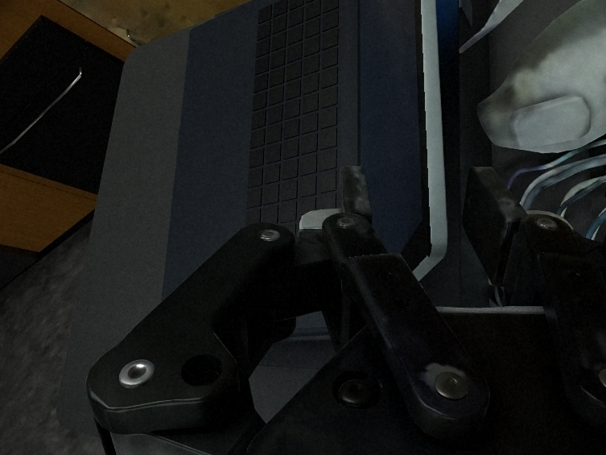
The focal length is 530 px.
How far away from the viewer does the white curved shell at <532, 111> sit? Around 36.2 cm
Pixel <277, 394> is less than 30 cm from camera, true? No
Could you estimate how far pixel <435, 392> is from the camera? Around 7.5 cm
